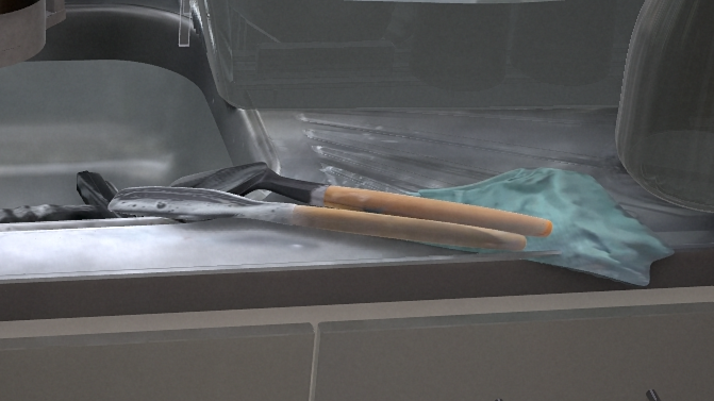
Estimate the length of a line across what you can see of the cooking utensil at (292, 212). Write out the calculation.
Actual span ≈ 29.2 cm
Edge pixels: (115, 196), (523, 235)
Apparent span = √((523 - 115)² + (235 - 196)²) = 410 px
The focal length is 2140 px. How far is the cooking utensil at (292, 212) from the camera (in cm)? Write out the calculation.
Distance from the camera = focal length × actual span / apparent span = 2140 × 29.2 / 410 = 152.4 cm
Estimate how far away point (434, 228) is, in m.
1.498
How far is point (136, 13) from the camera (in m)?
1.818
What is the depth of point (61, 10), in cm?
116.2
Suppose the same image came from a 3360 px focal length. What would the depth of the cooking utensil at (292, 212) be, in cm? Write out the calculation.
Distance from the camera = focal length × actual span / apparent span = 3360 × 29.2 / 410 = 239.3 cm
